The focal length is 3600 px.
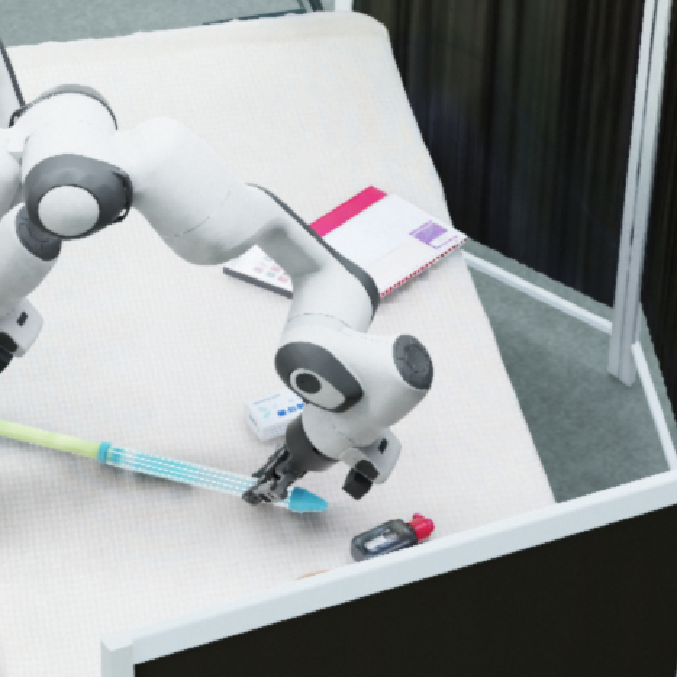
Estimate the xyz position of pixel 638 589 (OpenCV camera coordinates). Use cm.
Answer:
(26.0, 21.8, 312.3)

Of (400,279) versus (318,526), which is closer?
(318,526)

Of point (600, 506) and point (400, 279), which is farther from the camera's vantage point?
point (400, 279)

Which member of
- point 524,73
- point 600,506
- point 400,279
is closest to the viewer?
point 600,506

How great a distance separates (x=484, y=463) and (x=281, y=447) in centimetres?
27.9

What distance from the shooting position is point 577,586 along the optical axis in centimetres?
308.6

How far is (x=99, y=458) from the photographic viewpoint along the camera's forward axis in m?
4.47

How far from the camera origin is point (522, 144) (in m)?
5.54

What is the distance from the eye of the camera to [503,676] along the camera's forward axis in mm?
3127

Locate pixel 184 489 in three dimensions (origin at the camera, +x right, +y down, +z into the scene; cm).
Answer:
(-19.1, 18.7, 446.2)

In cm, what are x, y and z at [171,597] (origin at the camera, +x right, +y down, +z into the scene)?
(-20.0, 31.2, 432.6)

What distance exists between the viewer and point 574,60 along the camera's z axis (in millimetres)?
5362

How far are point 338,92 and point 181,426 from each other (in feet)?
2.31

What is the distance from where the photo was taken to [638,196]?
542.3 centimetres

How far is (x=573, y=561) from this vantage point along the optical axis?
3062mm

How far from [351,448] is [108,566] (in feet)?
1.12

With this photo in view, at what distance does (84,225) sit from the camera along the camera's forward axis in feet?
13.06

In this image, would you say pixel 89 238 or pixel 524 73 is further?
pixel 524 73

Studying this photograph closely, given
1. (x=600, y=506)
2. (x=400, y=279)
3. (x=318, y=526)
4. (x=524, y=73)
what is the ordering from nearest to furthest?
(x=600, y=506) < (x=318, y=526) < (x=400, y=279) < (x=524, y=73)

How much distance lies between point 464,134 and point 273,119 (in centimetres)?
67.1

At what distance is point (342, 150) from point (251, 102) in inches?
6.43

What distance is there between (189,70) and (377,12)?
58.1 cm

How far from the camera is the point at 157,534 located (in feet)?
14.45
